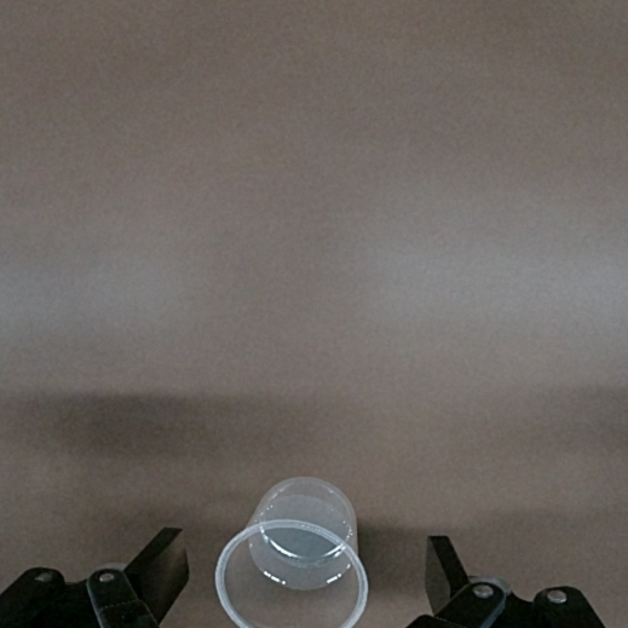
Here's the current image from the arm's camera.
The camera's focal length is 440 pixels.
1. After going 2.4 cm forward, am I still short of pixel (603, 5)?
yes
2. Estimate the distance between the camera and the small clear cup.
16.4 cm
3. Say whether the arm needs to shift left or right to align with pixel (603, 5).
right
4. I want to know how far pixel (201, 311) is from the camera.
18.3 cm
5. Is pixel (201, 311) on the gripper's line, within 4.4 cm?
no
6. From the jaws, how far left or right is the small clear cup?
0.8 cm left
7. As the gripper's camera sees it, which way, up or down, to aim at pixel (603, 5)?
up
